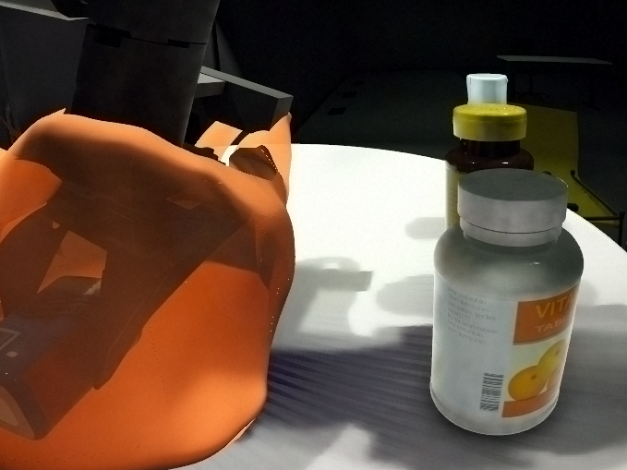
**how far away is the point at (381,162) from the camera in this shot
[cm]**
It's about 57.1 centimetres away.

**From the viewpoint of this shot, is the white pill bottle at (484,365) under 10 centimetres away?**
no

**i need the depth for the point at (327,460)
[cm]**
Looks like 17.0 centimetres.

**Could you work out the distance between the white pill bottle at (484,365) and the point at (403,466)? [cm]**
Around 4.9 centimetres, point to point.

